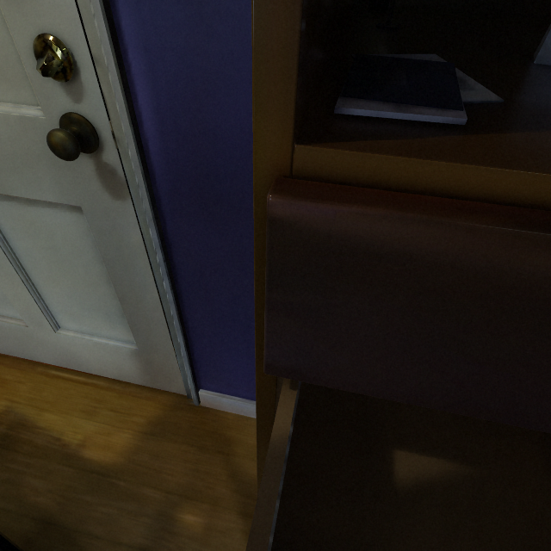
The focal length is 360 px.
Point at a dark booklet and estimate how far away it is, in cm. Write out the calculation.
Pixel: (414, 78)
Endpoints: (346, 80), (493, 93)
Apparent size = √((493 - 346)² + (93 - 80)²) = 148 px
Actual size ≈ 7.2 cm
Depth = focal length × actual size / apparent size = 360 × 7.2 / 148 = 17.5 cm
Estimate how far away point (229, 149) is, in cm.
57.6
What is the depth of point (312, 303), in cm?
16.1
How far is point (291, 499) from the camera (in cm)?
30.6
